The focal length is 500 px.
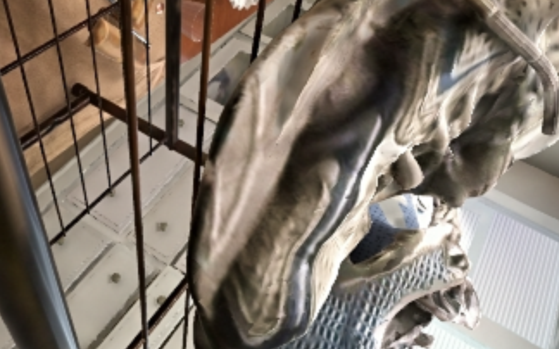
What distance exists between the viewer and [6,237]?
0.084 meters

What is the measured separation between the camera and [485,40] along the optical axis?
0.519 feet

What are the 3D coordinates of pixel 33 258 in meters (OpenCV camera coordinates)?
(-0.047, 0.016, 0.093)

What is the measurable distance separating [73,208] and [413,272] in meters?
1.797

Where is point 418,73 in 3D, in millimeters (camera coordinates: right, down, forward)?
(40, -30, 151)

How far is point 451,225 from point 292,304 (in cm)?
17.1

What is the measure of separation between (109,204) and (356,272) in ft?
5.741

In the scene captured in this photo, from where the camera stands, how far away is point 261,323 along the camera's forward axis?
14.4 cm

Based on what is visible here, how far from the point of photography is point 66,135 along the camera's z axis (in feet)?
1.950

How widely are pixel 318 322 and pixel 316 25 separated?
14.6 cm

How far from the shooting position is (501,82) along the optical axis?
184 millimetres

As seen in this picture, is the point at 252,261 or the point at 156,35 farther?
the point at 156,35

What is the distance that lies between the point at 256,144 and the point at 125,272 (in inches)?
66.01

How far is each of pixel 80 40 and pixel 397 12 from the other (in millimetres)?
434

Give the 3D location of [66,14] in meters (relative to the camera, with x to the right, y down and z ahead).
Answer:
(-0.210, -0.157, 0.467)

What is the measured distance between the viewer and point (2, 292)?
0.316ft

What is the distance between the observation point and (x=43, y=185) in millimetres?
1855

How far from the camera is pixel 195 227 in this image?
0.449 feet

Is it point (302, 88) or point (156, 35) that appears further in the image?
point (156, 35)

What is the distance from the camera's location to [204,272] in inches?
5.49
